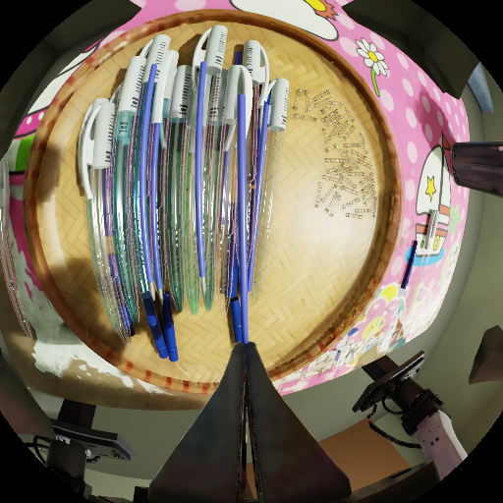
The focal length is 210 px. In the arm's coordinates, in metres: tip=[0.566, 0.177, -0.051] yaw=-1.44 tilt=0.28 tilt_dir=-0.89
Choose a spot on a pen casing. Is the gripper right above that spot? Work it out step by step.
Pen casing: at (160, 49)
Going straight down, the gripper lands at: (229, 306)
Offset right in the picture ≈ -0.036 m
Offset up in the picture ≈ 0.153 m
Picture right, in the arm's axes = (cos(yaw), sin(yaw)) = (cos(-1.44), sin(-1.44)) = (0.130, -0.991)
Picture up, in the arm's axes = (-sin(yaw), cos(yaw)) = (0.991, 0.130)
Move = offset right × picture right + offset up × picture up = -0.036 × (0.130, -0.991) + 0.153 × (0.991, 0.130) = (0.147, 0.056) m
Target = tip + move = (0.566, 0.177) + (0.147, 0.056) = (0.713, 0.233) m
Length of the move = √(0.147² + 0.056²) = 0.157 m
Lined up (within 0.02 m)? 0.157 ≥ 0.02, so no
